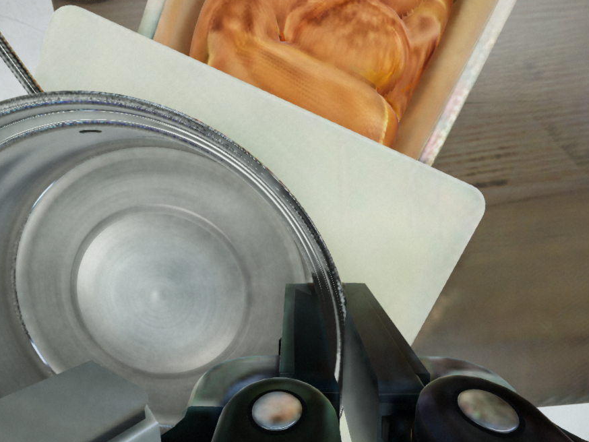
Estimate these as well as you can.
How far off is the surface at <406, 189> from the surface at <239, 185>? Report lengths in centimetres. Digits only. 5.4
Which is further off, the surface at <152, 175> or the surface at <578, 228>? surface at <578, 228>
Guess how far the surface at <50, 73> is from the lens. Report lengths in centimetres. Digits only. 9.9
What's the depth of the surface at <250, 116> in this frame? Report lengths in centimetres. Digits only. 10.3
What's the depth to the surface at <215, 327>? Report lengths in centimetres. Digits only. 9.4
Checking: how far is the surface at <578, 228> from the surface at <250, 116>? Report lengths in centimetres. Digits only. 23.8
